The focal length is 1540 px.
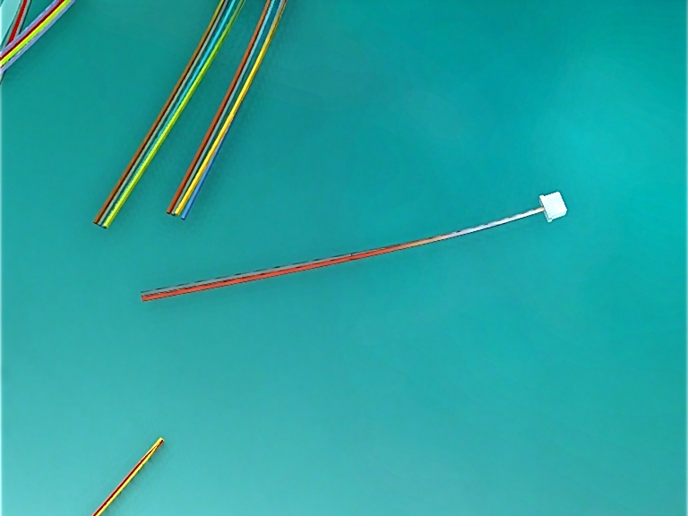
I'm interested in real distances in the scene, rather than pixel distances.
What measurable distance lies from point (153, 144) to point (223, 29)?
33 millimetres

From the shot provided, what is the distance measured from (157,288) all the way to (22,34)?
0.072 metres

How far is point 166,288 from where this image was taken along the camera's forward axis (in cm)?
33.7

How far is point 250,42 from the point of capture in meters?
0.356

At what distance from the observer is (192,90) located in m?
0.352

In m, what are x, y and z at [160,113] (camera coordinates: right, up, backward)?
(-0.042, 0.033, -0.351)

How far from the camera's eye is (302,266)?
1.104ft

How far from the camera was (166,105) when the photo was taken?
35.2cm

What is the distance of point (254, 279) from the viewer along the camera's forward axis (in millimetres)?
337

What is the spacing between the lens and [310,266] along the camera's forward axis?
33.6cm

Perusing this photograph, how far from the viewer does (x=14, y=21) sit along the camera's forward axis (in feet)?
1.190

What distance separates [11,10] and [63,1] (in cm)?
1.3

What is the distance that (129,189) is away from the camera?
1.126ft

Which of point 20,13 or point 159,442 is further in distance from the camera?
point 20,13

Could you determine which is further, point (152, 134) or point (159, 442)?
point (152, 134)

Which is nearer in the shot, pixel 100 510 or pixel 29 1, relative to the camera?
pixel 100 510

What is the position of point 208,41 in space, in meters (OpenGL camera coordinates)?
(-0.031, 0.050, -0.357)

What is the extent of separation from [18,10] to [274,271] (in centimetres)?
9.1

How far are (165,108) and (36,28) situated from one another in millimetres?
38

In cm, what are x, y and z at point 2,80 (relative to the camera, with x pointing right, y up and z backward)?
(-7.9, 4.1, -35.8)
